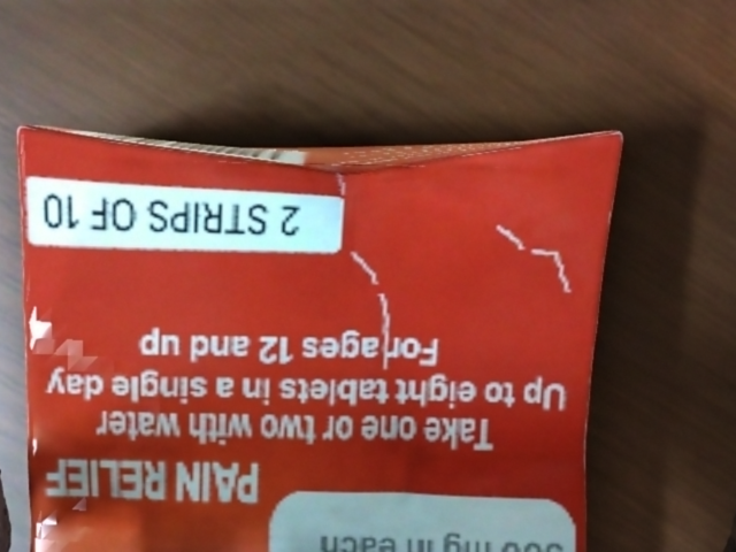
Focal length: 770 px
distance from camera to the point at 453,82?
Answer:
11.8cm
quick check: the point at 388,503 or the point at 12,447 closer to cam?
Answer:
the point at 388,503
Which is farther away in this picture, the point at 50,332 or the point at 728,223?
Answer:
the point at 728,223
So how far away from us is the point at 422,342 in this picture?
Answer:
9.0cm
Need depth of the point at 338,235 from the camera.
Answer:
9.0cm
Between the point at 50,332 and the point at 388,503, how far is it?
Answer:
4.4cm
